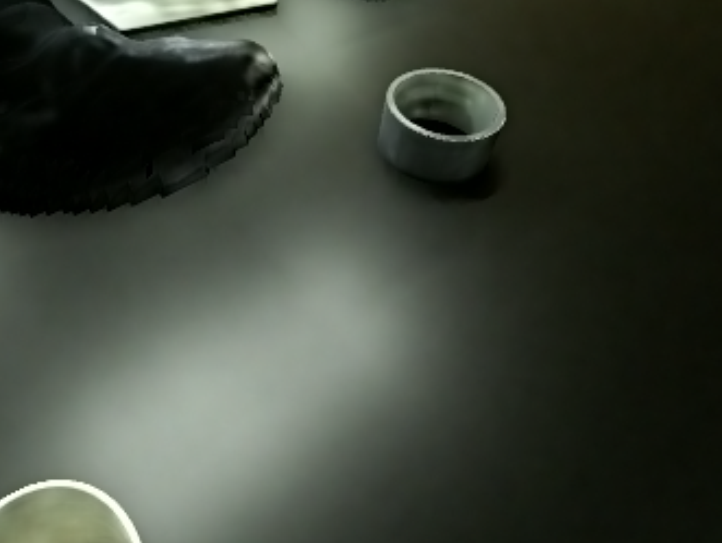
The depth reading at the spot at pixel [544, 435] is 410 mm.
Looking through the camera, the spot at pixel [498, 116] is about 487 mm away.
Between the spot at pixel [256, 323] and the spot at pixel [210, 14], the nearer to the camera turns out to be the spot at pixel [256, 323].
